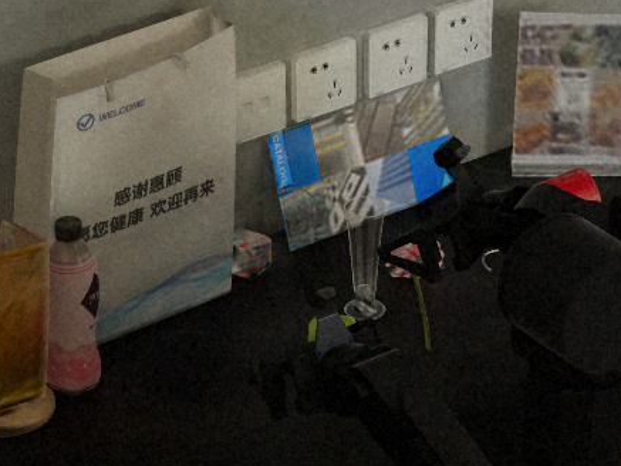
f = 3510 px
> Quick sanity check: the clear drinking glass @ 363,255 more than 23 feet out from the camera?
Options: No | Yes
No
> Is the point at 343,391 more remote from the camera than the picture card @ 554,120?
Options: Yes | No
No
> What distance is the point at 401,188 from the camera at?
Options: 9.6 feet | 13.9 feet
13.9 feet
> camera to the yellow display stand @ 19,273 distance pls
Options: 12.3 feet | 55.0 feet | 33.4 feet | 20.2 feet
12.3 feet
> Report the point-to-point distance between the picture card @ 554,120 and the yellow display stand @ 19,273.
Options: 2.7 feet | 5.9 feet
2.7 feet
